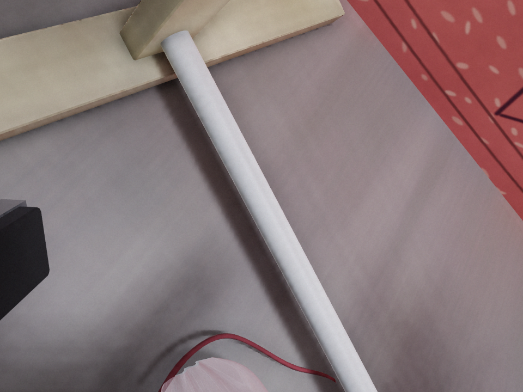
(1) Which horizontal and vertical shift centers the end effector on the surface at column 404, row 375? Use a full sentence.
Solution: To line the gripper up with the surface at column 404, row 375, it should move 59mm to the right and 135mm down.
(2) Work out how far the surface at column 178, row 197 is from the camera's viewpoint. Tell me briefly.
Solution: The surface at column 178, row 197 sits 205mm from the camera.
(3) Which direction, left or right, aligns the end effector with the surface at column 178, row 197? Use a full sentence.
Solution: With respect to the fingers, the surface at column 178, row 197 is located on the left.
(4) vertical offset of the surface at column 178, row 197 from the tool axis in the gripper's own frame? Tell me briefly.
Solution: You'd move 30mm down.
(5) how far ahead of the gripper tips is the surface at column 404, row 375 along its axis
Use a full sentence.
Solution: Counting only the direction the gripper points, the surface at column 404, row 375 is ahead of the jaw tips by 139mm.
